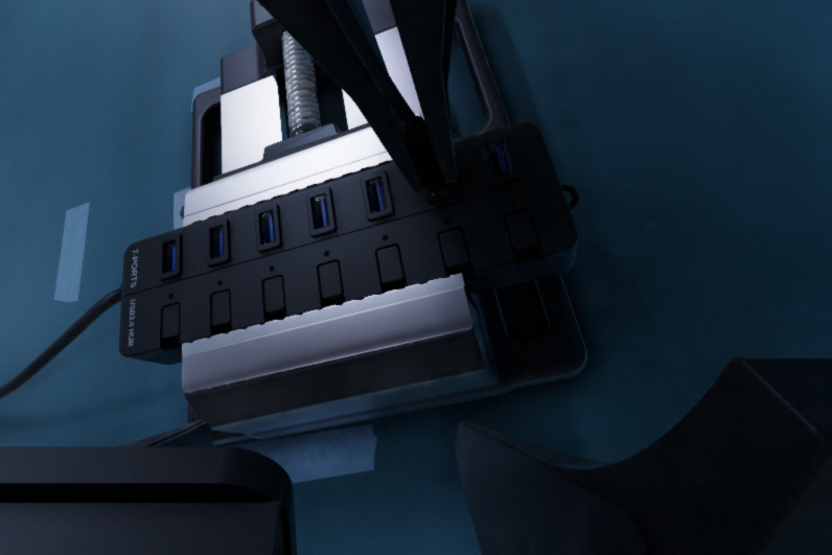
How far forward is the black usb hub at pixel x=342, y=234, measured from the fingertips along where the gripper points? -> 1.8 inches
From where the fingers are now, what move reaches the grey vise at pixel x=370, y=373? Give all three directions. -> right: 0.4 inches, up: 0.5 inches and forward: 0.4 inches
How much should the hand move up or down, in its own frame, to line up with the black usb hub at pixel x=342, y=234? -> up: 1.7 inches
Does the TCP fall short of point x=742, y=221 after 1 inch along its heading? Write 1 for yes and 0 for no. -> 1
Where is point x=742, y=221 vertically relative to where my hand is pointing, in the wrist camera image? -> up: 1.7 inches
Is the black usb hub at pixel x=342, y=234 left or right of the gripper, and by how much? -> right: 0.1 inches
